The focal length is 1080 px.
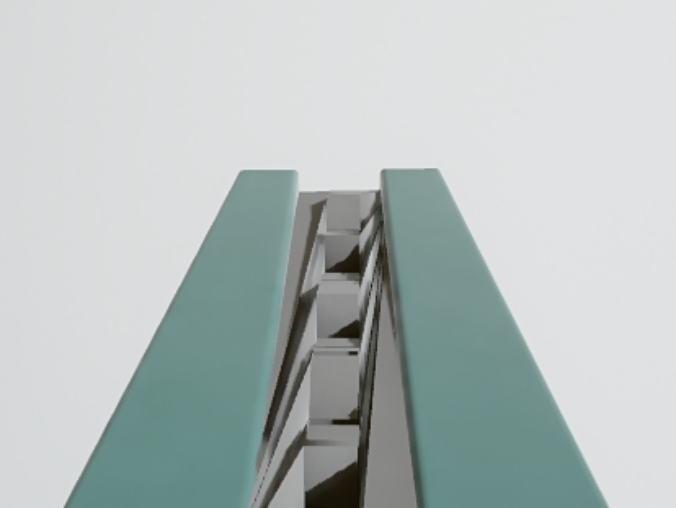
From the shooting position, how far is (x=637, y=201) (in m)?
0.18

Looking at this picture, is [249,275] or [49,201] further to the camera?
[49,201]

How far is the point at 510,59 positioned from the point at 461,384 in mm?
141

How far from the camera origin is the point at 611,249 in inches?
7.01

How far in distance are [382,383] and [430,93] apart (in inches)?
5.51

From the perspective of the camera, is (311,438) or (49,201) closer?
(311,438)

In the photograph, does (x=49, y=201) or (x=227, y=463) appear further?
(x=49, y=201)

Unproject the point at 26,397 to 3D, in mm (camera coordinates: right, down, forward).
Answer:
(-58, 27, 199)

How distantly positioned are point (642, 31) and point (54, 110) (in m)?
0.10

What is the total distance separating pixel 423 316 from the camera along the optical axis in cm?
5.0

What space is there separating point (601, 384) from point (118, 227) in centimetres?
8.8

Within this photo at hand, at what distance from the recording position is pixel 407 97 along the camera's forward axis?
0.18 metres

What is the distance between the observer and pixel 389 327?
51 millimetres

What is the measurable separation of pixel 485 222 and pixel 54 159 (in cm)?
7.8

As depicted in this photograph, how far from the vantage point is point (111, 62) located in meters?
0.19

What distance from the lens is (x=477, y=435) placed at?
40mm

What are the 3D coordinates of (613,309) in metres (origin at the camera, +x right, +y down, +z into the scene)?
(0.045, 0.009, 0.179)

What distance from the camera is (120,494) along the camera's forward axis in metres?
0.04

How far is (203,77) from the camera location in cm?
18.7

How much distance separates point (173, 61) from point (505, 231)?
65 mm

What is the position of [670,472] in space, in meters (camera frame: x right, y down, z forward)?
(0.054, 0.036, 0.180)
